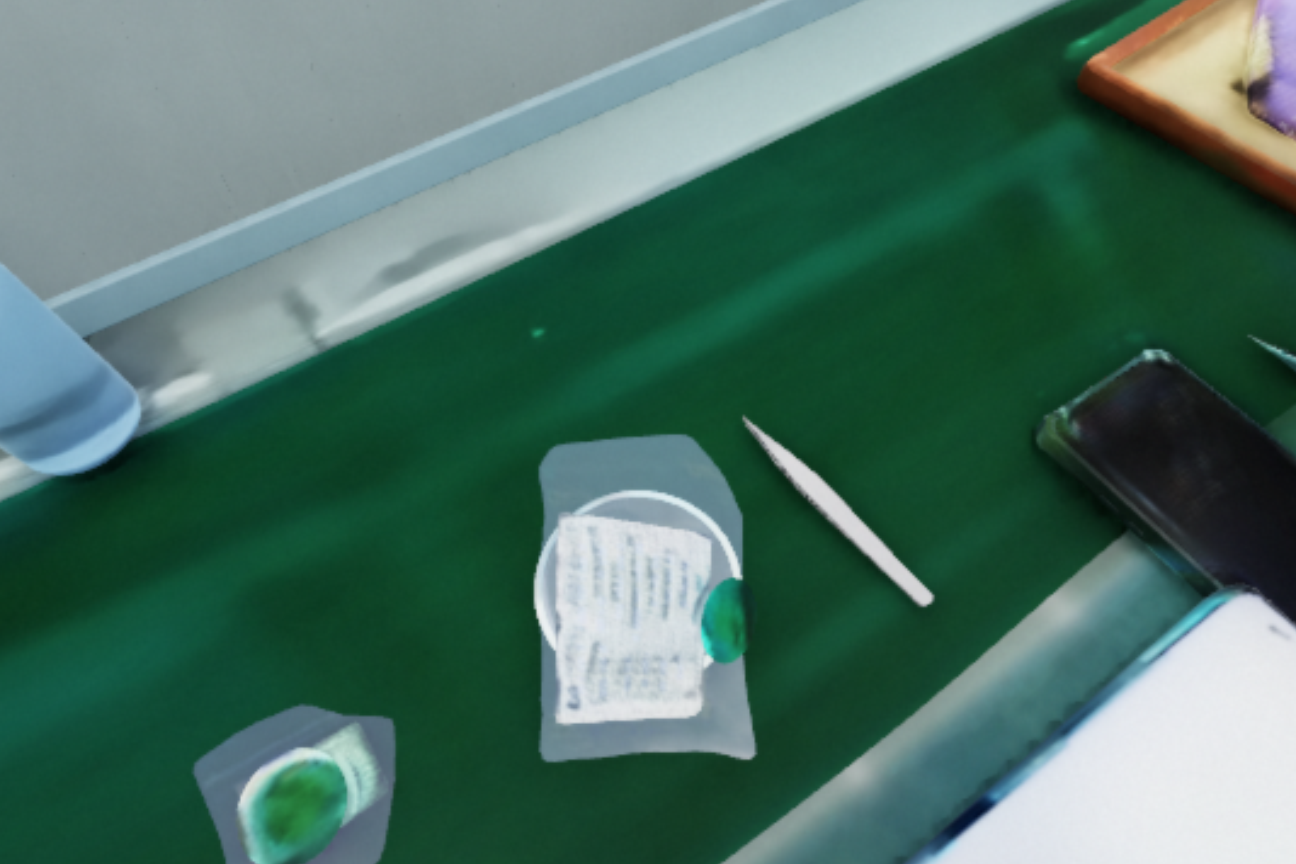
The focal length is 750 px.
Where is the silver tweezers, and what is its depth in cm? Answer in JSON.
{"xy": [833, 510], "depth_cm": 32.3}
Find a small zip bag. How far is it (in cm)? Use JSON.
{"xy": [294, 765], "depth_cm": 27.9}
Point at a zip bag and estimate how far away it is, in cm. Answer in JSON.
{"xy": [610, 683], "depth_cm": 24.3}
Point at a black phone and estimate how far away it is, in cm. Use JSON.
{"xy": [1149, 464], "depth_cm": 32.3}
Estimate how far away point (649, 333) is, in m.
0.382
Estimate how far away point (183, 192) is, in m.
0.357
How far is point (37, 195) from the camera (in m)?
0.323
